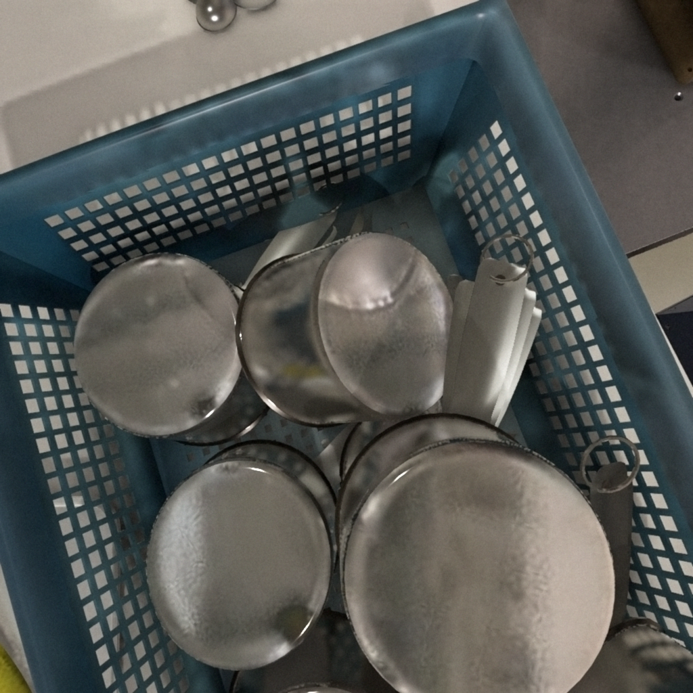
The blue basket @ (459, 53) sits eighteen centimetres from the camera.
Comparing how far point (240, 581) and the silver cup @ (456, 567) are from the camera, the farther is point (240, 581).
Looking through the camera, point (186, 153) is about eighteen centimetres away.
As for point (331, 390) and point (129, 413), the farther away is point (129, 413).
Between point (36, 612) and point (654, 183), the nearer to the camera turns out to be point (36, 612).
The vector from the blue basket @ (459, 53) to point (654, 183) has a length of fifty-five centimetres.
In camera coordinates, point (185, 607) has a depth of eighteen centimetres.
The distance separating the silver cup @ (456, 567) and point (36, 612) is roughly fifteen centimetres.
